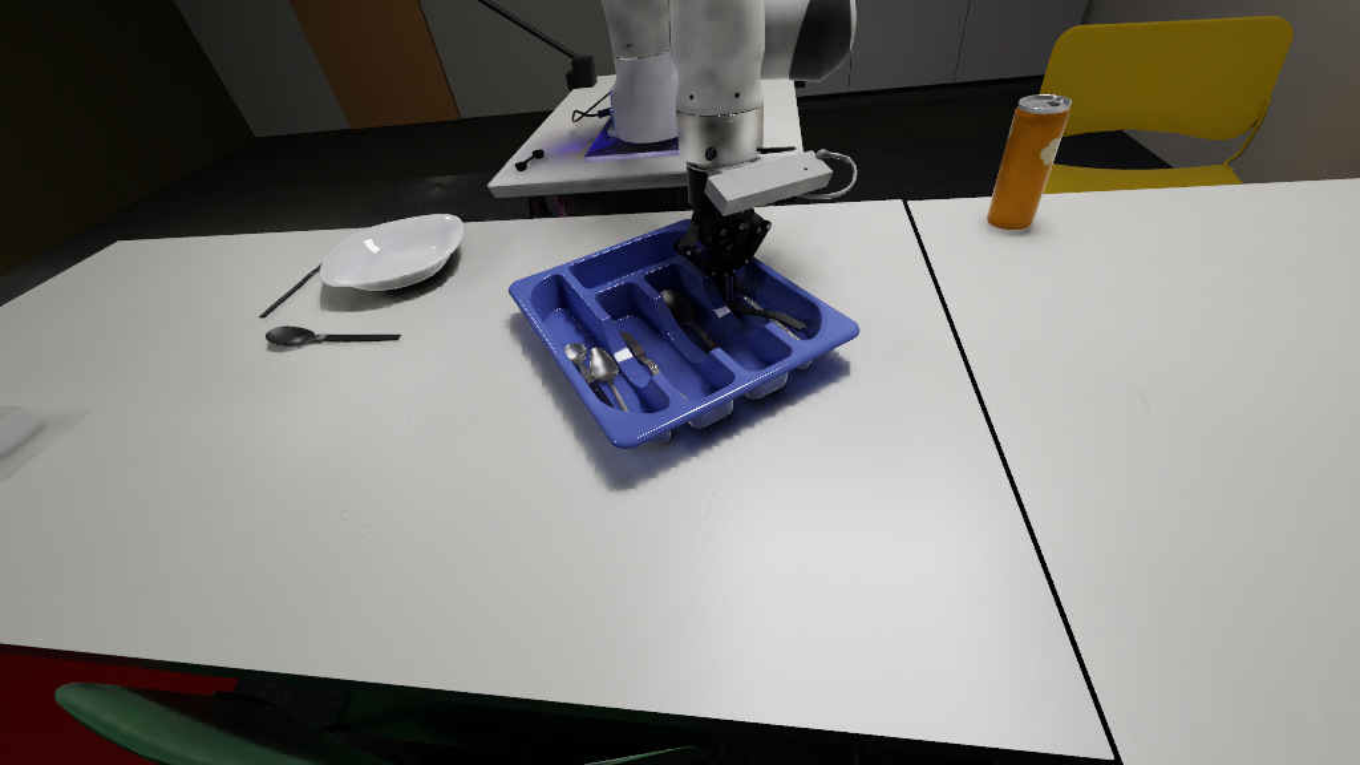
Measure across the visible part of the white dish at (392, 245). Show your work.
True span: about 20.9 cm
Edges: (320, 271), (462, 239)
Span in pixels = sqrt((462 - 320)^2 + (271 - 239)^2) = 146 px
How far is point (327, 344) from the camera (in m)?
0.738
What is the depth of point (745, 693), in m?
0.363
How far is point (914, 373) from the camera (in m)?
0.568
